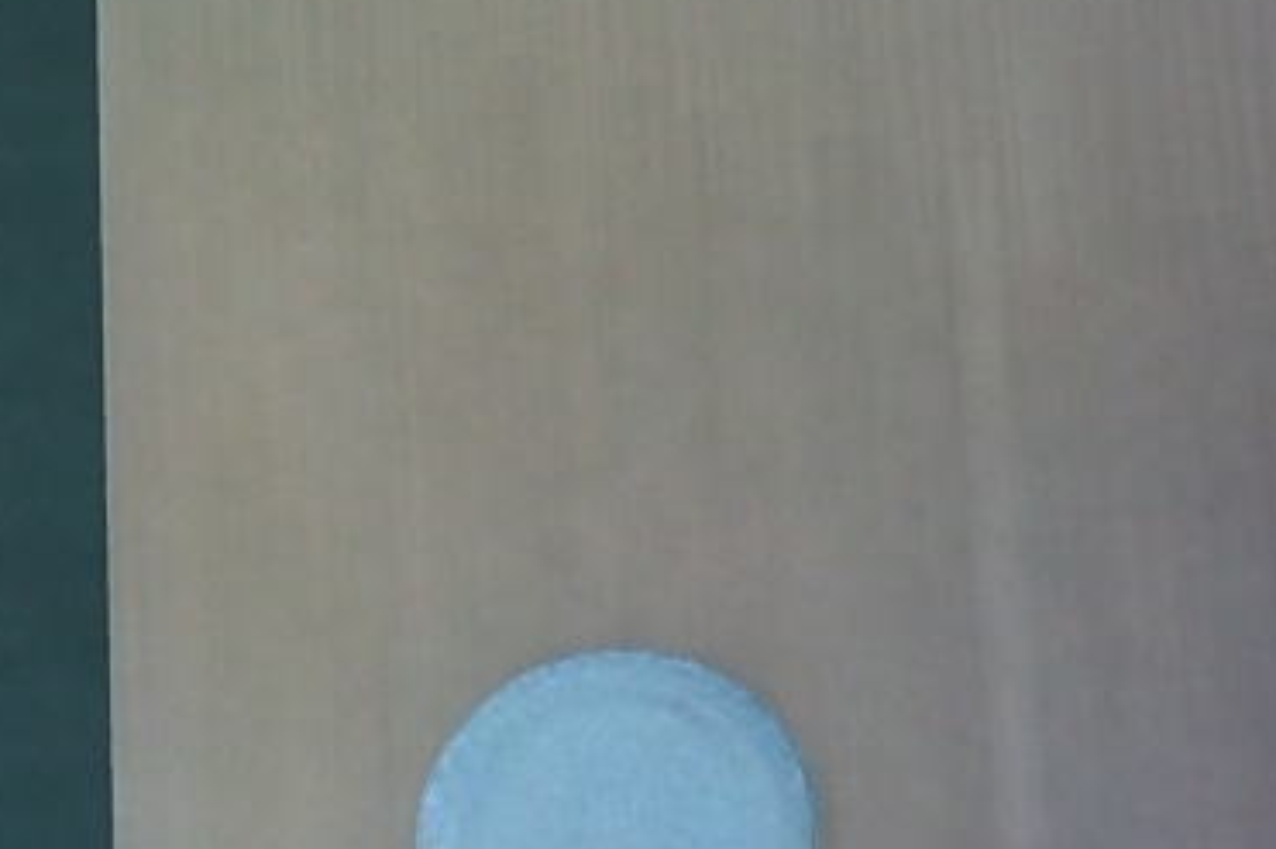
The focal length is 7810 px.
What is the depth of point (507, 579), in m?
1.55
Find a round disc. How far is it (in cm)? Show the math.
Pixel: (655, 836)
Edge pixels: (420, 807), (818, 807)
Size in pixels = 818 - 420 = 398 px
True size ≈ 7.8 cm
Depth = focal length × true size / size in pixels = 7810 × 7.8 / 398 = 153.1 cm
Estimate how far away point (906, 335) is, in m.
1.56
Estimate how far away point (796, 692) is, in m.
1.53
